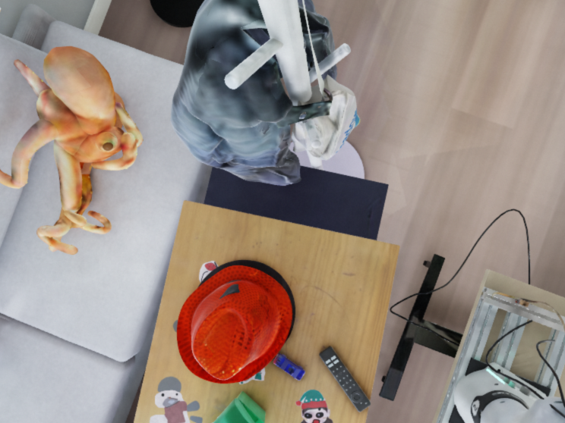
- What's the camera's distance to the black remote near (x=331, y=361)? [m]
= 0.99
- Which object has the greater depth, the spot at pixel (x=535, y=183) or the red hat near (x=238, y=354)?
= spot at pixel (x=535, y=183)
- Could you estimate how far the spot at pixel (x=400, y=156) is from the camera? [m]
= 1.94
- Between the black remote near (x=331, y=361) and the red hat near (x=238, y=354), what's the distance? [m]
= 0.22
